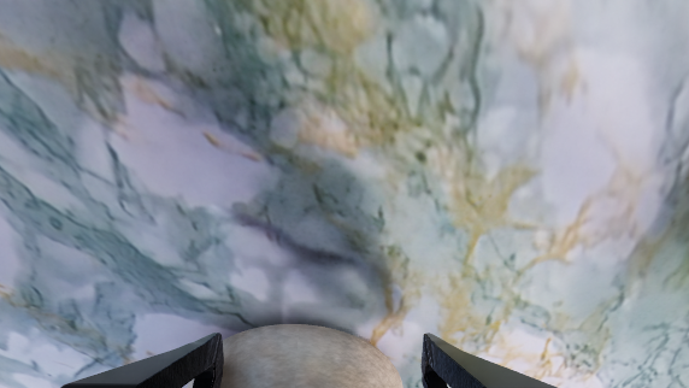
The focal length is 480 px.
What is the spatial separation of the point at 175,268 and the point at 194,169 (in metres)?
0.046

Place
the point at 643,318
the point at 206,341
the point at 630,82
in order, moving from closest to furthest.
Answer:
the point at 630,82 < the point at 206,341 < the point at 643,318

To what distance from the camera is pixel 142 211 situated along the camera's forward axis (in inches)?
6.60

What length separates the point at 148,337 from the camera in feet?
0.669

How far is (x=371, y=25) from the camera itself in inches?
5.35

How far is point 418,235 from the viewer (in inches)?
6.92

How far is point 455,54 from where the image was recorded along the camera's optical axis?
0.461ft

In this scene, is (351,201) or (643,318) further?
(643,318)

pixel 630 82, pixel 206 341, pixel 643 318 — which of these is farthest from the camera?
pixel 643 318

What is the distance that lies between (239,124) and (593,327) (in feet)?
0.555

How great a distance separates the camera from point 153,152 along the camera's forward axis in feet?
0.510

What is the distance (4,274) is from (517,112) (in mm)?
194

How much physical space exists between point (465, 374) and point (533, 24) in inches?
3.79

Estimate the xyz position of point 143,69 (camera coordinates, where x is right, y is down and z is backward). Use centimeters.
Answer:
(-5.7, -3.5, -14.1)

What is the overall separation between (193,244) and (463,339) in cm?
12.1

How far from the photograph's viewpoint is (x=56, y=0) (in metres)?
0.131

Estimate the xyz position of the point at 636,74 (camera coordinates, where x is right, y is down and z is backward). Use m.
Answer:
(0.085, -0.034, -0.145)

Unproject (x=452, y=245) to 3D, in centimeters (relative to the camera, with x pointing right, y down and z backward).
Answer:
(4.0, 2.0, -17.9)

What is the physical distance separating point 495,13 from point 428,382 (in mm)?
123

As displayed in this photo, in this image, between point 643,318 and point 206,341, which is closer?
point 206,341

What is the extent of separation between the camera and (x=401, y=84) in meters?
0.145

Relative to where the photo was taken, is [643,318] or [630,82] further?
[643,318]

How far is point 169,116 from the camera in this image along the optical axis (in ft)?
0.489
